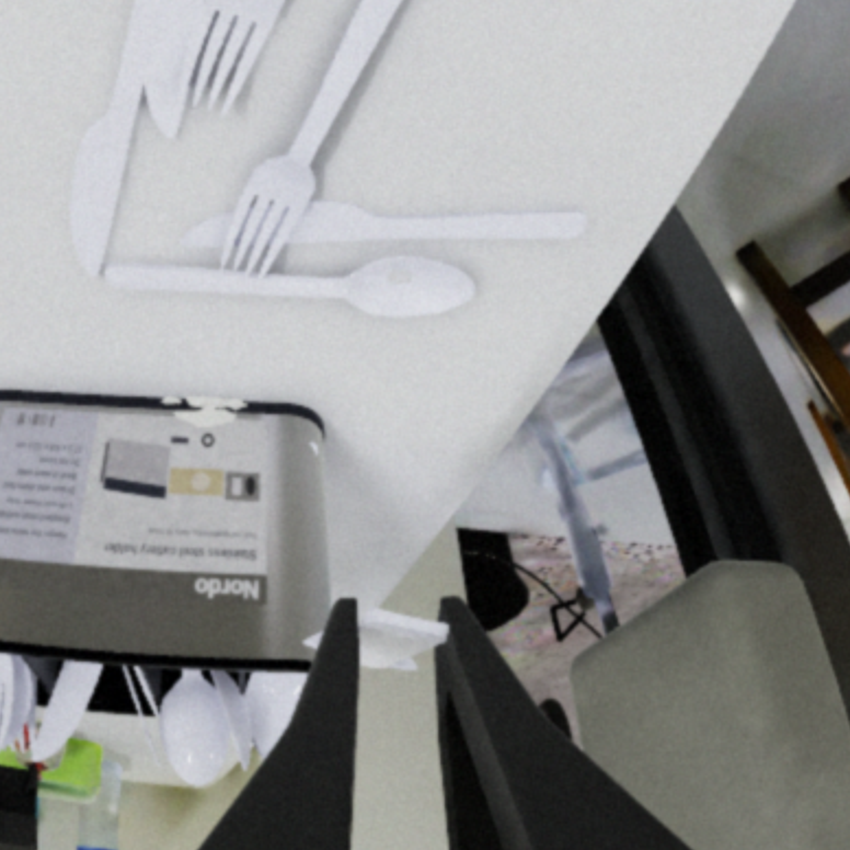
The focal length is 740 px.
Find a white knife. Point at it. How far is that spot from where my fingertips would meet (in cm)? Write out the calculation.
Where the fingertips would meet: at (396, 620), depth ≈ 11.6 cm
White knife: at (355, 217), depth ≈ 27.7 cm
Ahead = object depth - fingertip depth = 27.7 - 11.6 = 16.1 cm
Right of the fingertips ≈ -0.3 cm
Down from the fingertips ≈ -9.3 cm
Distance = √(ahead² + right² + down²) = √(16.1² + (-0.3)² + (-9.3)²) = 18.6 cm
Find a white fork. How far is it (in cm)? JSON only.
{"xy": [288, 174], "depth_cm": 25.8}
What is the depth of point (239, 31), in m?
0.22
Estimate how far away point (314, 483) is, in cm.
33.2
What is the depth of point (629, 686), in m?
0.41
